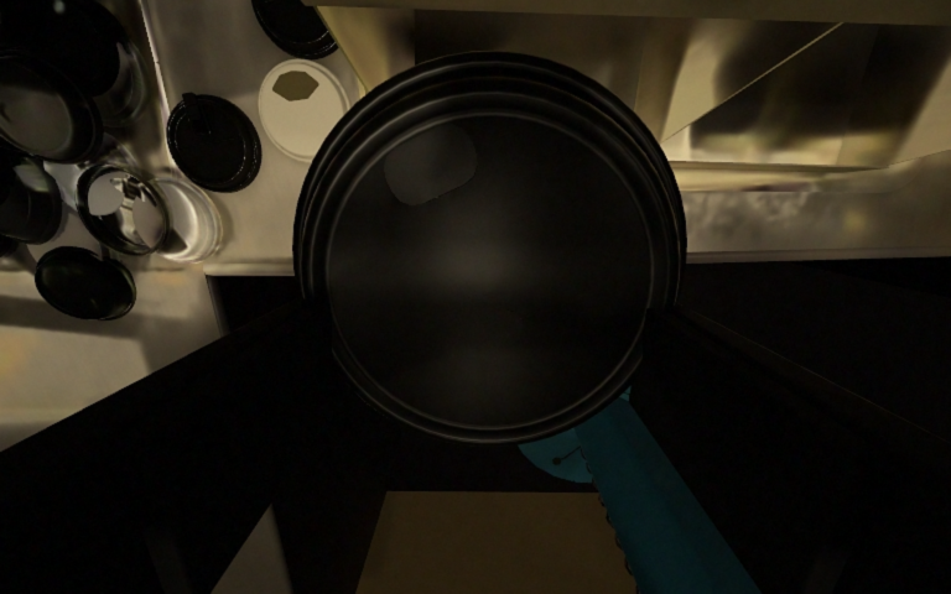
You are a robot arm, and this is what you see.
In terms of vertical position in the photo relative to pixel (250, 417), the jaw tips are further up.
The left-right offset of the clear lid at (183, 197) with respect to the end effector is 30.2 centimeters left.
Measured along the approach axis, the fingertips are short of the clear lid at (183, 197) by 28.8 centimeters.
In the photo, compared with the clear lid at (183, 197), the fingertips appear lower.
